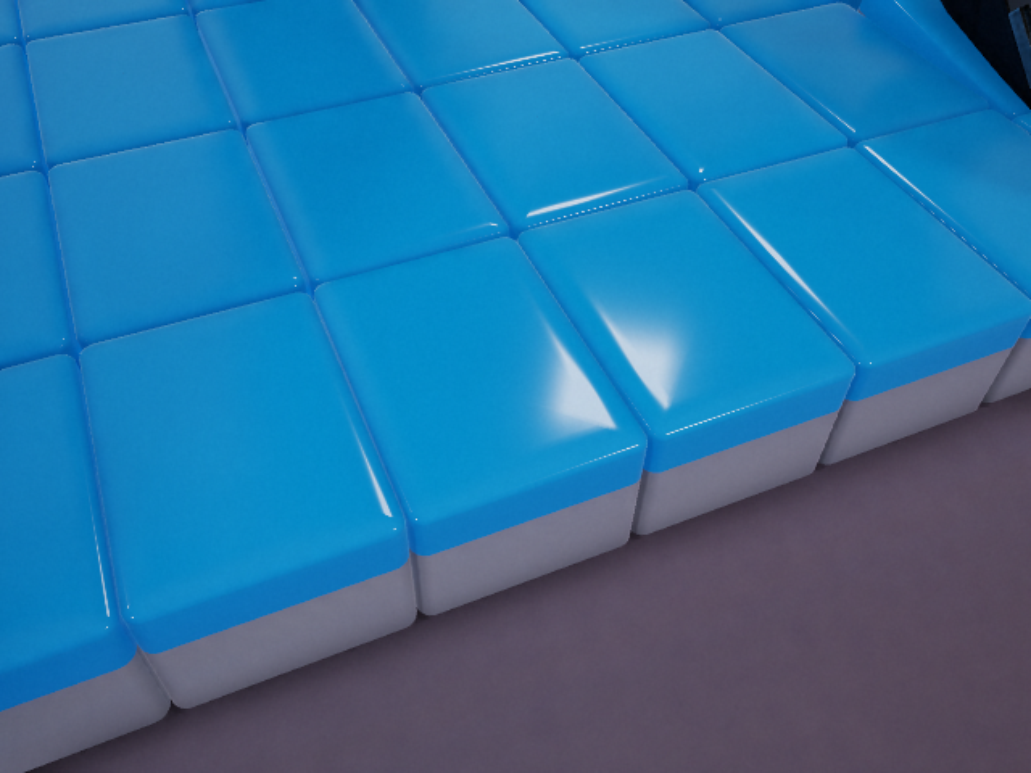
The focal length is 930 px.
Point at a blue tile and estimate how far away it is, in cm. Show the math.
Pixel: (171, 197)
Edges: (63, 258), (273, 207)
Apparent size = sqrt((273 - 63)^2 + (258 - 207)^2) = 216 px
Actual size ≈ 3.6 cm
Depth = focal length * actual size / apparent size = 930 * 3.6 / 216 = 15.5 cm
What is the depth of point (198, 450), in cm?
12.8
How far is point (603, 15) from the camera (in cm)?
21.7
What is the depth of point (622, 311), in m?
0.149
